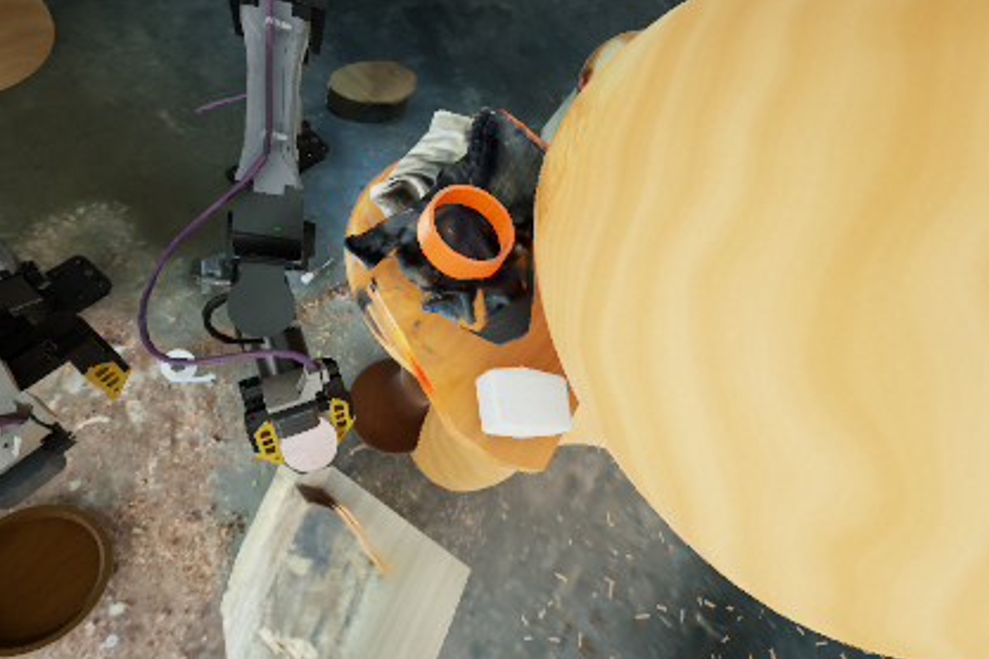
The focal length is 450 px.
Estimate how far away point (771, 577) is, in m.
0.225
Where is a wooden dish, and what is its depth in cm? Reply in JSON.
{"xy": [10, 581], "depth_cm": 53.9}
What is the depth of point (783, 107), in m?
0.189
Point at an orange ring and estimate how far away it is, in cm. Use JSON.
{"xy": [458, 266], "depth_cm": 29.7}
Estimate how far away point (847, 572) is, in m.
0.198
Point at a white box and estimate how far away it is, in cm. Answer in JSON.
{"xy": [532, 411], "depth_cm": 29.5}
